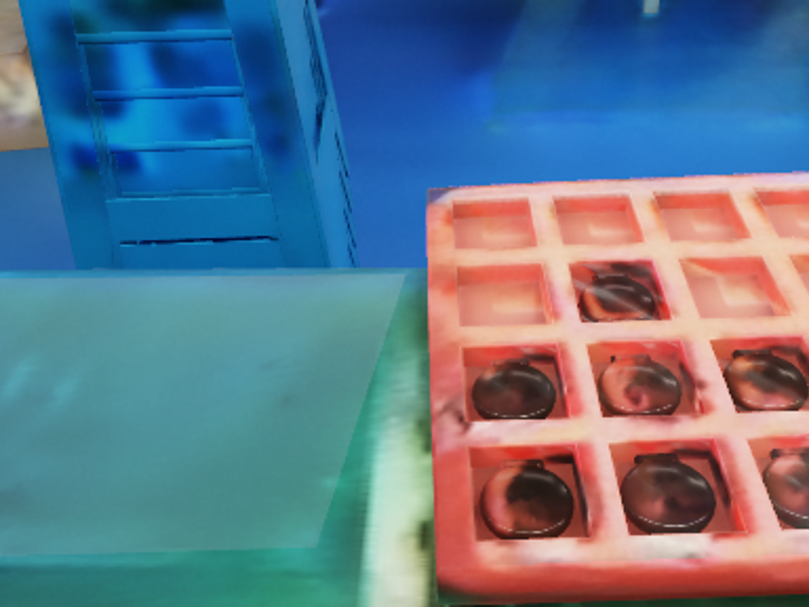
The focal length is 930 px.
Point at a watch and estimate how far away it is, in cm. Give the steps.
Location: (675, 502)
Opposite edges: (619, 490), (722, 483)
Apparent size = √((722 - 619)² + (490 - 483)²) = 103 px
Actual size ≈ 4.9 cm
Depth = focal length · actual size / apparent size = 930 · 4.9 / 103 = 44.2 cm
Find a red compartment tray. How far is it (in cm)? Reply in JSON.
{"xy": [780, 256], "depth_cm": 56.4}
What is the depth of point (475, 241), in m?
0.606
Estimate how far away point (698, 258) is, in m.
0.565
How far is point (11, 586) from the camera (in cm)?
42.9
